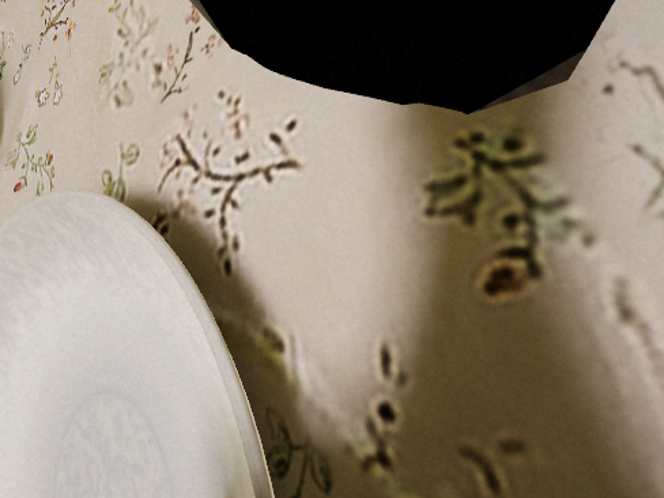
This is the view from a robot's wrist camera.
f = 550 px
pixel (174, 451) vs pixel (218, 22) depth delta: 5.0 in
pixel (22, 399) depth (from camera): 7.3 in
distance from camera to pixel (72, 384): 6.8 in
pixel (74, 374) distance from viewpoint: 6.8 in
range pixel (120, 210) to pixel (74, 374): 3.1 in
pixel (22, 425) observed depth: 7.3 in
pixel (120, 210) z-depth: 4.8 in
